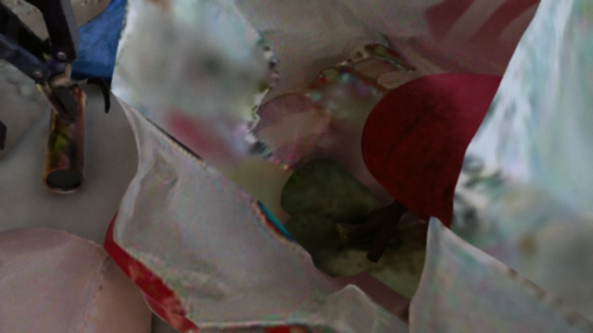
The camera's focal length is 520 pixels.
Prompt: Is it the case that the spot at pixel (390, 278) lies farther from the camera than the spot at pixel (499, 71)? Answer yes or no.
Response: no

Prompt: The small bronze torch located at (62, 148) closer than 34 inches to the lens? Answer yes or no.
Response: yes

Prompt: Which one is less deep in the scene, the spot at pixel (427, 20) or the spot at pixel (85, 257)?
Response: the spot at pixel (85, 257)

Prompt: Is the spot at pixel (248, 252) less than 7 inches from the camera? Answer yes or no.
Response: no

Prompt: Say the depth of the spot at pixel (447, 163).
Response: 8.2 inches

